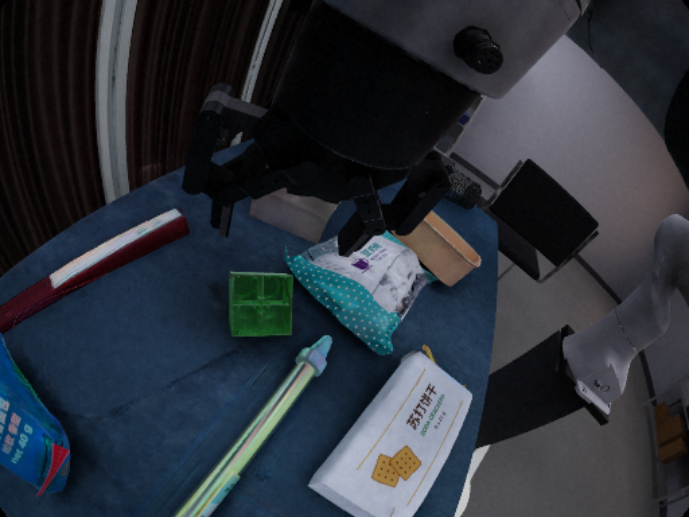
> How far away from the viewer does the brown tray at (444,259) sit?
42.5 centimetres
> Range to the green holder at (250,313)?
30.7 centimetres
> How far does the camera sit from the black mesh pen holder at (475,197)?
69.0 centimetres
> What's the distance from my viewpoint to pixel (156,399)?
21.0 centimetres
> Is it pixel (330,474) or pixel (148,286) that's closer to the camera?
pixel (330,474)
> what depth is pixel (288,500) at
19.6 centimetres
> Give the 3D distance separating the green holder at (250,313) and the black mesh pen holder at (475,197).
62.2 centimetres
